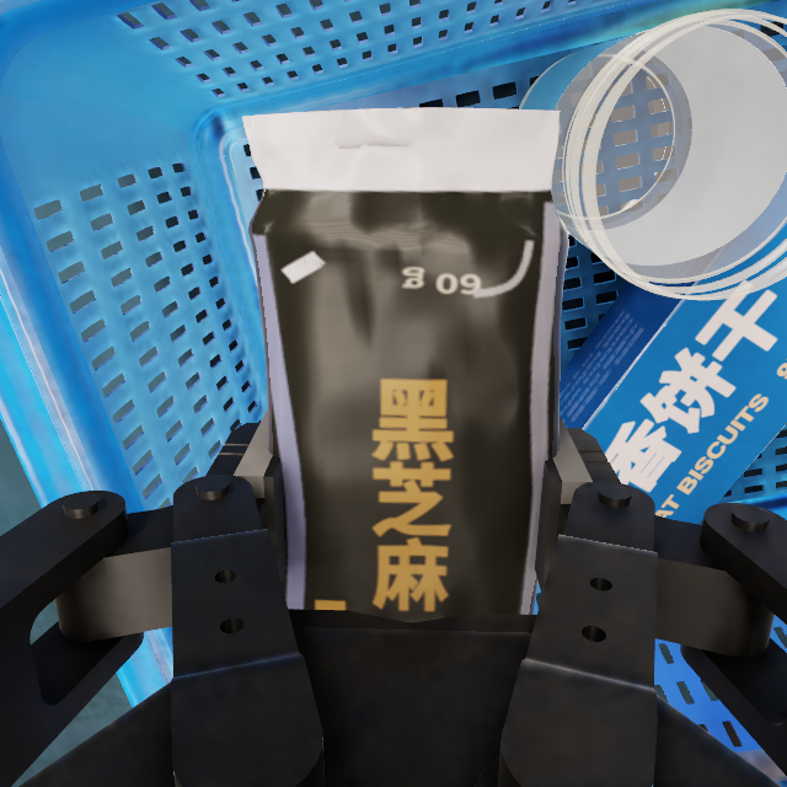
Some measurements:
**In 3D, how far are the fingertips from the plastic jar at column 684, row 171, in millimeters?**
84 mm.

